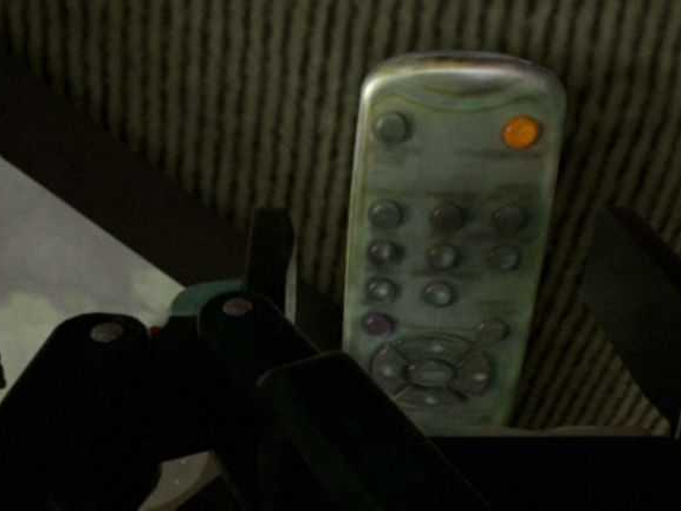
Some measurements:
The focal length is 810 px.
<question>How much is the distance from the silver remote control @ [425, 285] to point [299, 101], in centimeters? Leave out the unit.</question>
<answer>6</answer>
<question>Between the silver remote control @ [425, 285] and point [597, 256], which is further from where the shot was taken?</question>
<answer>silver remote control @ [425, 285]</answer>
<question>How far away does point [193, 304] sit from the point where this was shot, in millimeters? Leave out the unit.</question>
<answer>131</answer>
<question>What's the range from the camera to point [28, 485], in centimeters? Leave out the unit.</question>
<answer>9</answer>
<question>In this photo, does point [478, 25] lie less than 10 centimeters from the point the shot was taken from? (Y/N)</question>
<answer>N.</answer>
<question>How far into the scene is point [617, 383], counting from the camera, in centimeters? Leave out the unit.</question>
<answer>25</answer>
